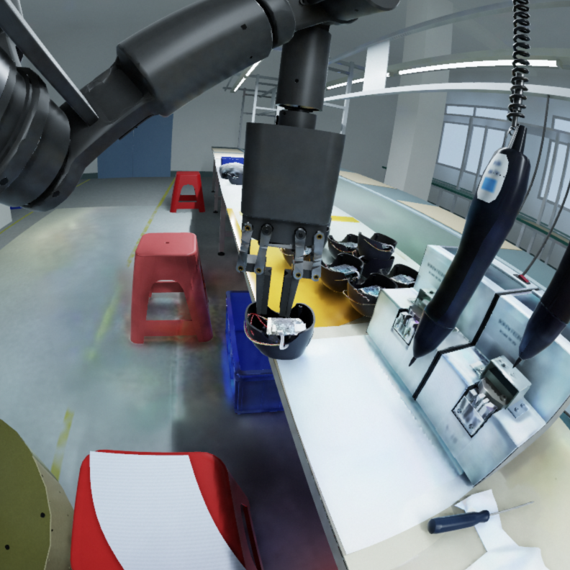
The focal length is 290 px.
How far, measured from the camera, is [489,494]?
0.196m

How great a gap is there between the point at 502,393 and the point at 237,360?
2.910 ft

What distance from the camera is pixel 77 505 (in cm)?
31.5

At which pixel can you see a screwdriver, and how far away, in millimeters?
(433,527), 167 millimeters

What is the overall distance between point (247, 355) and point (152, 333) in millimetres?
479

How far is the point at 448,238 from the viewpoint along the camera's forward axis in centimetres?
106.8

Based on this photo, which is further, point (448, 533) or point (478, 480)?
point (478, 480)

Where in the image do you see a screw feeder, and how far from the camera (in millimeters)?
(488, 423), 206 millimeters

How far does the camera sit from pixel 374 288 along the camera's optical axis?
497 mm

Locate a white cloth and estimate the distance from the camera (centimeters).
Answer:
(479, 529), 16.4 centimeters

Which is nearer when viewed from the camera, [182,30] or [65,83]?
[65,83]

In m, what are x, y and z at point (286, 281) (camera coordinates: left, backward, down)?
(-0.001, -0.329, -0.004)

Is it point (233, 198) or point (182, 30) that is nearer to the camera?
point (182, 30)

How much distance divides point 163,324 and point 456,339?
1.296 m

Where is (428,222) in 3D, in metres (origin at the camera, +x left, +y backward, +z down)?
(-0.695, -1.275, -0.295)

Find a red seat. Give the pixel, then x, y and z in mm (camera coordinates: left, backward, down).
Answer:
(99, 550), at (287, -263, 434)

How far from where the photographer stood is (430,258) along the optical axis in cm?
37.2

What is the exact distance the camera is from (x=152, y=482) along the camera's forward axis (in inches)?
15.84

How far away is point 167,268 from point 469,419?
124.9 cm

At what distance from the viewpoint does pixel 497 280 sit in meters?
0.302

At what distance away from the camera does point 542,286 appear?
74.5cm

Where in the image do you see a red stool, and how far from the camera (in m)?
[183,264], 1.254 m
